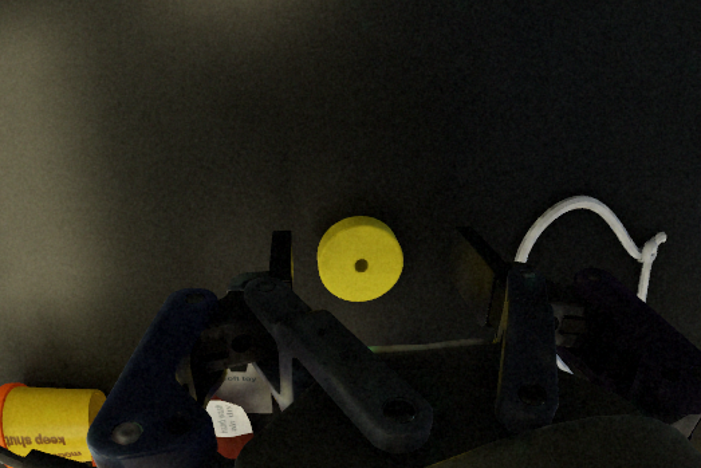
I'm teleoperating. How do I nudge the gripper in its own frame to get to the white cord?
9.9 centimetres right, 1.5 centimetres up and 0.8 centimetres forward

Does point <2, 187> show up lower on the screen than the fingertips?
No

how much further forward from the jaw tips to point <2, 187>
Approx. 1.5 centimetres

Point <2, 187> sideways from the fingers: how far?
16.2 centimetres left

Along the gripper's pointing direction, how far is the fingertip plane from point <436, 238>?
Approx. 1.4 centimetres

